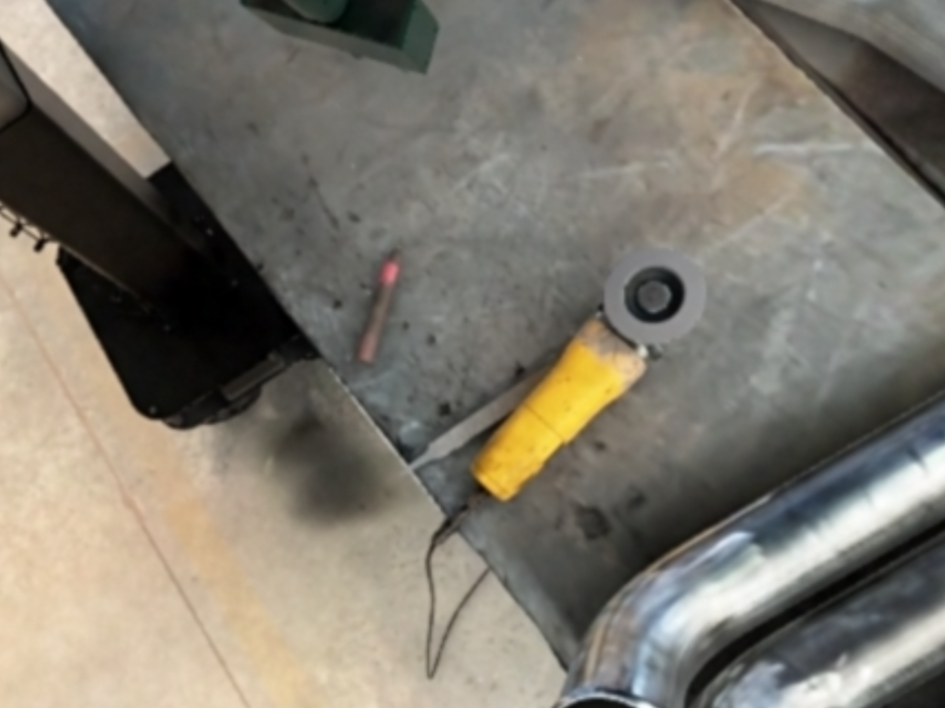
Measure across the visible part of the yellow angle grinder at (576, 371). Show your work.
Real size ≈ 28.9 cm
Endpoints: (473, 475), (690, 259)
Size in the image = √((690 − 473)² + (475 − 259)²) = 306 px
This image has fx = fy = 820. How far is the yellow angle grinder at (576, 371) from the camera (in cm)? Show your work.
Depth = focal length × real size ÷ size in the image = 820 × 28.9 ÷ 306 = 77.4 cm
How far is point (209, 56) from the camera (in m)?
1.000
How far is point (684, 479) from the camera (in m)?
0.841
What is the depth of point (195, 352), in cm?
157.9
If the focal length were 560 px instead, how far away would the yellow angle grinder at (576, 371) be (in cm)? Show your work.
Depth = focal length × real size ÷ size in the image = 560 × 28.9 ÷ 306 = 52.9 cm
